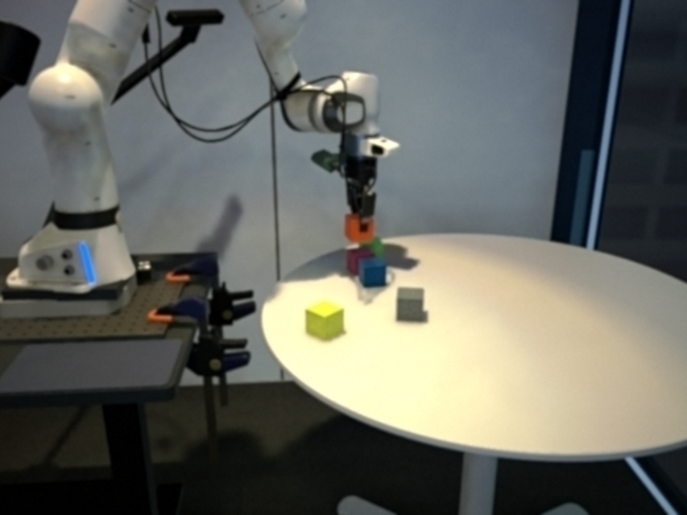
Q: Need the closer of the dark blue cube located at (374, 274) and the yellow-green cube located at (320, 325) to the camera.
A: the yellow-green cube
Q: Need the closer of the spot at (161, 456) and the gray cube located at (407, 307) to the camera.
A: the gray cube located at (407, 307)
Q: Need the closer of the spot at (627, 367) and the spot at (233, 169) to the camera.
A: the spot at (627, 367)
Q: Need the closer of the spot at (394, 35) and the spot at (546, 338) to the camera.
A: the spot at (546, 338)
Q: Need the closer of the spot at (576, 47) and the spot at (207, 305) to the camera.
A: the spot at (207, 305)
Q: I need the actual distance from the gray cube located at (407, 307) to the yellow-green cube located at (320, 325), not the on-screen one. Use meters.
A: approx. 0.19 m
